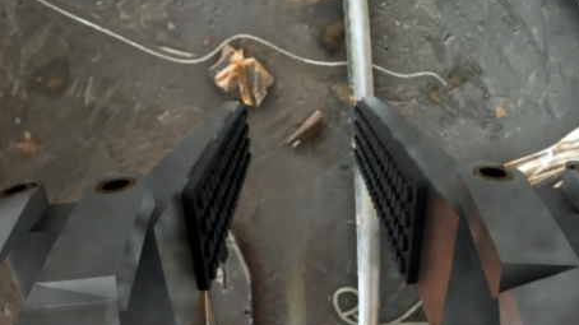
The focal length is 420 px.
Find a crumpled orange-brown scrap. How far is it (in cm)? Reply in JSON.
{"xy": [234, 79], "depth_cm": 22.0}
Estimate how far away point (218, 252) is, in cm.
7.9
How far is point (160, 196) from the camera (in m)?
0.062
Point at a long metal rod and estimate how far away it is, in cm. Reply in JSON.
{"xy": [355, 21], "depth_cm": 22.8}
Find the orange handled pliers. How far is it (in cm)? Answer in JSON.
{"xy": [225, 312], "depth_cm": 23.3}
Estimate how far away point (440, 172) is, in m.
0.067
